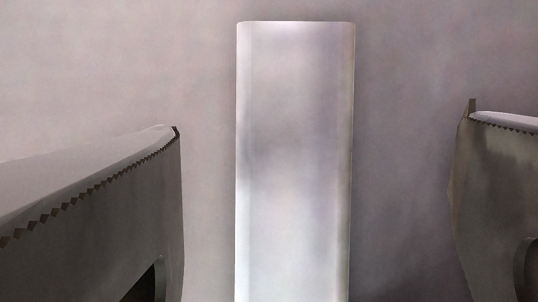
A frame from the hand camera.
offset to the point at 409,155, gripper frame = Right: 0.02 m, down: 0.02 m and forward: 0.03 m.
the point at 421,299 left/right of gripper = Right.
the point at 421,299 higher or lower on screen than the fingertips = Lower.
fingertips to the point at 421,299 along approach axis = 0.02 m.
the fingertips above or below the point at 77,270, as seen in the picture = Above.
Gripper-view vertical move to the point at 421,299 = Down.
